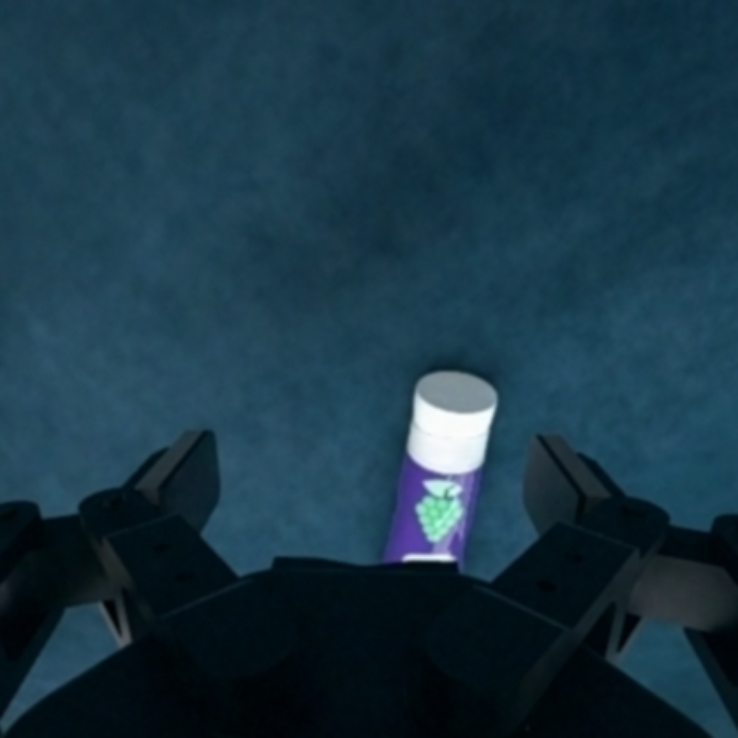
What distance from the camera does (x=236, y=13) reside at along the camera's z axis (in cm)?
18.6

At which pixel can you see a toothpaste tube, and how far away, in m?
[428,490], 0.228 m

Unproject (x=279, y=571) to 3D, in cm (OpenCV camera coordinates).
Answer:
(-1.4, 3.3, 8.3)

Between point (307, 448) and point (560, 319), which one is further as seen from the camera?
point (307, 448)

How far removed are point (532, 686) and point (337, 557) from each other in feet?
0.803

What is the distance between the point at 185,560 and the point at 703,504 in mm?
277

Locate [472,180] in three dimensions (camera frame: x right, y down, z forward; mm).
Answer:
(37, -66, 206)

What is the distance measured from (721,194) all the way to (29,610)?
0.809 ft

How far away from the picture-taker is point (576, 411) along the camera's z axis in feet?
0.809

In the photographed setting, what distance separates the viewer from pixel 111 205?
0.210 metres

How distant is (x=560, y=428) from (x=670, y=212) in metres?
0.096

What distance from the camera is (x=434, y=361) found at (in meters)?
0.236

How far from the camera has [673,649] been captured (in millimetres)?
317

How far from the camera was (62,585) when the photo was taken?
0.097 m

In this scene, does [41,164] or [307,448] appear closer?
[41,164]

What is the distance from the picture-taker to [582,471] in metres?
0.119

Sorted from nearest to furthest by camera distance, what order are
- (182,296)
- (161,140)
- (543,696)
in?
(543,696) < (161,140) < (182,296)

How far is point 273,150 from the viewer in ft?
0.663
